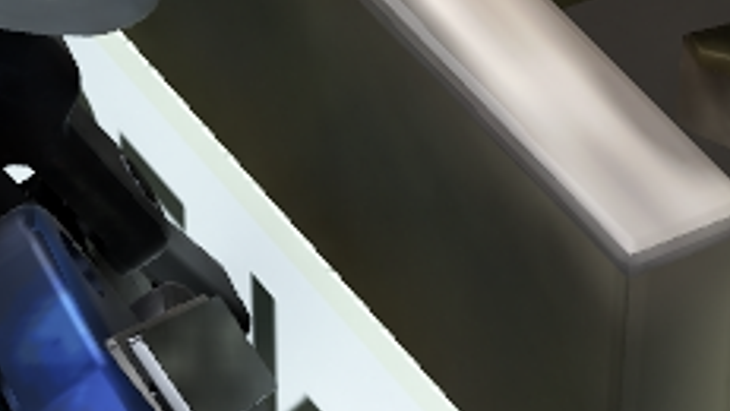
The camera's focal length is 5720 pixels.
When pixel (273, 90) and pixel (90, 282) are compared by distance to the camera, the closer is pixel (90, 282).
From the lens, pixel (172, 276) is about 497 mm away.
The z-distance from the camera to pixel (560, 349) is 462 mm.
